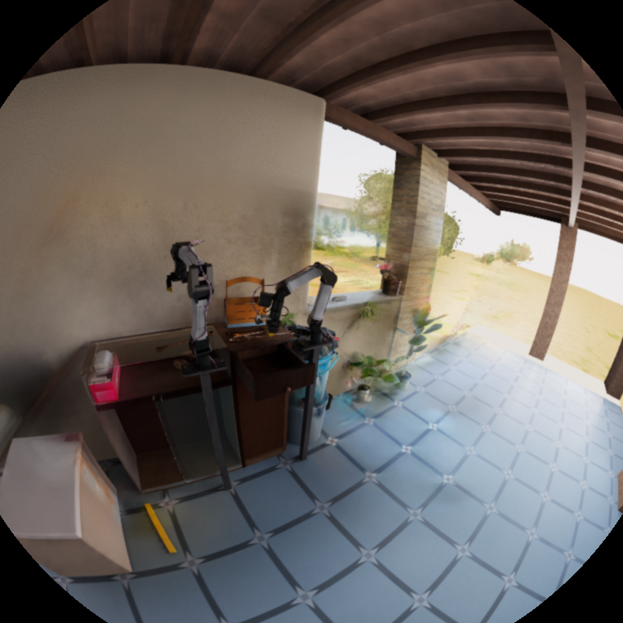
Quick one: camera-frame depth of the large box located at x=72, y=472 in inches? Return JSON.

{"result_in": 26.4}

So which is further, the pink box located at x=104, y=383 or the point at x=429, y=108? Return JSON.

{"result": "point at x=429, y=108"}

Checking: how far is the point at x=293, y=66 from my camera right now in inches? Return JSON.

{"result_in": 45.4}

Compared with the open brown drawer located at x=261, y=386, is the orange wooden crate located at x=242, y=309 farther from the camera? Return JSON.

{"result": true}

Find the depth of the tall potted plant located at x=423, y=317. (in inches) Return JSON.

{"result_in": 101.2}

